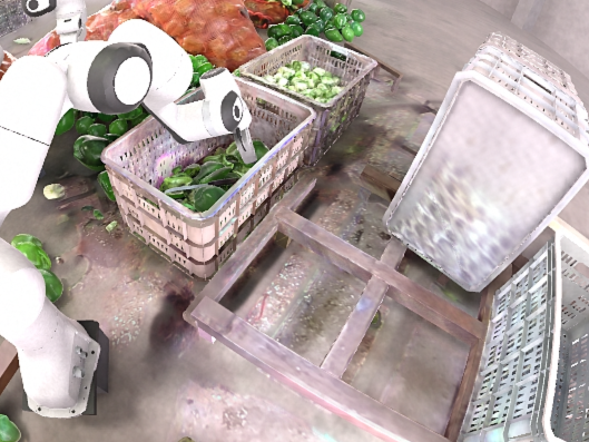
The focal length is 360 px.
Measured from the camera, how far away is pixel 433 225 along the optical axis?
86.9cm

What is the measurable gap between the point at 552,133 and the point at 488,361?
0.55 metres

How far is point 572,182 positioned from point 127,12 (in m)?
1.74

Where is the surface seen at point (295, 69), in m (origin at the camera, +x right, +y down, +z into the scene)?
(0.009, -0.623, 1.375)

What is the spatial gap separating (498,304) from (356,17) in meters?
2.18

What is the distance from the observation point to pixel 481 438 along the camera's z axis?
55.2 cm

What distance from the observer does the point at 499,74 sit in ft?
2.04

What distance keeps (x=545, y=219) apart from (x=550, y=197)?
0.170 ft

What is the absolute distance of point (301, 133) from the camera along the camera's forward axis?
97.8 cm

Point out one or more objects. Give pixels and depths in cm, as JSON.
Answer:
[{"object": "plastic crate", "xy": [245, 70], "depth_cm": 116.1}, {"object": "upended crate", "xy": [500, 159], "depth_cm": 65.5}]

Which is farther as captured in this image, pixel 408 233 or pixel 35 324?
pixel 408 233

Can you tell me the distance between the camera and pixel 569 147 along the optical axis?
537 mm

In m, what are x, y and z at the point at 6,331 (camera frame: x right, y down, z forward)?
(-0.349, 0.130, 0.316)

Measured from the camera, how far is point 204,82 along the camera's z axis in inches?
31.30

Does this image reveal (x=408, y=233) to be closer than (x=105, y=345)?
No

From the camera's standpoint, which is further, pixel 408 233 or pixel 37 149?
pixel 408 233

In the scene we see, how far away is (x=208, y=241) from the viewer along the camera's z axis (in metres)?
0.79

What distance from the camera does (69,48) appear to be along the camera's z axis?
403mm
